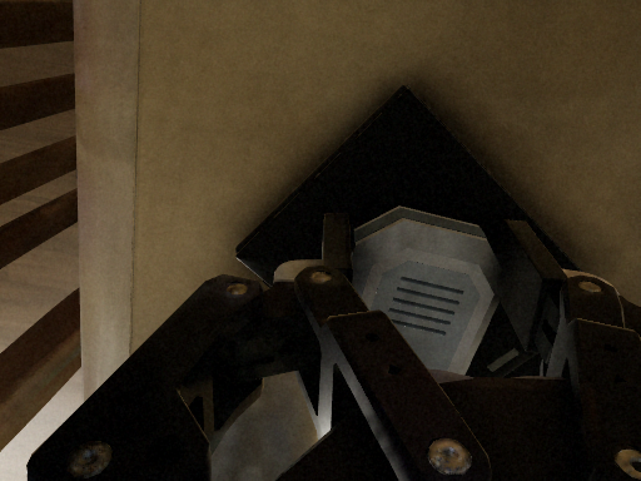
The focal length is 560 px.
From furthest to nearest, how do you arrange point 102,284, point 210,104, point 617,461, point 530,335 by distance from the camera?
point 102,284, point 210,104, point 530,335, point 617,461

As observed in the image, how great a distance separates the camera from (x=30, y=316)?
46.20 inches

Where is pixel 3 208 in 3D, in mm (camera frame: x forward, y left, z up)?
(1065, 608, 61)

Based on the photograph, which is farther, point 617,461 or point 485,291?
point 485,291

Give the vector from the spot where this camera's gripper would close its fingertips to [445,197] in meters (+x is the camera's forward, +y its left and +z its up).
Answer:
(0.003, -0.009, 0.014)

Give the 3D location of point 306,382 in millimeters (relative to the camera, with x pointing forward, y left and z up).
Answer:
(123, 3, -32)

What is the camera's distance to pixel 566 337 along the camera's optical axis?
0.106 metres

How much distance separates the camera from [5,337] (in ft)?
3.942

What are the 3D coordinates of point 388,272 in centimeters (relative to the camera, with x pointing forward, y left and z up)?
(15.1, -1.9, -0.9)

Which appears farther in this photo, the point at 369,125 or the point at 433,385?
the point at 369,125

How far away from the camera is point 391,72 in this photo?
0.174m

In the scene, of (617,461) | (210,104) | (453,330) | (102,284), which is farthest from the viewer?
(102,284)

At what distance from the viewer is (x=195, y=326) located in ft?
0.337

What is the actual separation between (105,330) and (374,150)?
131 millimetres

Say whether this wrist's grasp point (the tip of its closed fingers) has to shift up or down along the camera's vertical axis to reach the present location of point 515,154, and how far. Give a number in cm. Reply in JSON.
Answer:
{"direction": "up", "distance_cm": 2.9}

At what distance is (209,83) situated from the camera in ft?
0.583

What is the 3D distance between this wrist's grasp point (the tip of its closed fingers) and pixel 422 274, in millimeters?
21

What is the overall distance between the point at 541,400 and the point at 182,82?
14.1cm

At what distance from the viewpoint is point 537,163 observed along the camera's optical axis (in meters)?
0.184

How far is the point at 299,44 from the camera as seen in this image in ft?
0.562

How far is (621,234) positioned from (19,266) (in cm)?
116.9

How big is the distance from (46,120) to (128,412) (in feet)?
3.409

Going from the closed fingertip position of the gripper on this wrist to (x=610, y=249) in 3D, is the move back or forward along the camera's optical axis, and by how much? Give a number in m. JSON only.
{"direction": "forward", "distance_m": 0.027}

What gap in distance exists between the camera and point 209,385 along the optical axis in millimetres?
101

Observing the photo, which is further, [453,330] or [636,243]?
[636,243]

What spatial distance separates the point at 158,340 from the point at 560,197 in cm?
14.6

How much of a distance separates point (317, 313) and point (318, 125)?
90 mm
